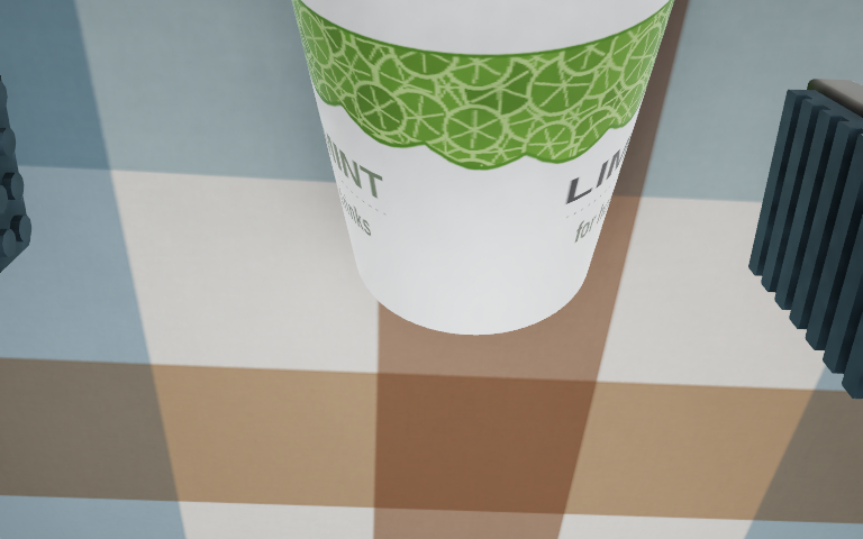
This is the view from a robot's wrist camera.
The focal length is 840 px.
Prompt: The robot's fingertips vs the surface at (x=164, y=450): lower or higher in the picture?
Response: higher

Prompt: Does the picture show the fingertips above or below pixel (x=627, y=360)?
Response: above

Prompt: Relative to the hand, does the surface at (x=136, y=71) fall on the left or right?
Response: left

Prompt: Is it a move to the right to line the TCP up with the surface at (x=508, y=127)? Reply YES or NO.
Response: YES

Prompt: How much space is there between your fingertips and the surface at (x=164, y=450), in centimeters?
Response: 18.8 cm

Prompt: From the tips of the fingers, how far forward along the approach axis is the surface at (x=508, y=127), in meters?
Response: 0.015 m

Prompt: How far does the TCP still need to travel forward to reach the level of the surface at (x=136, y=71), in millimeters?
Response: 80 mm

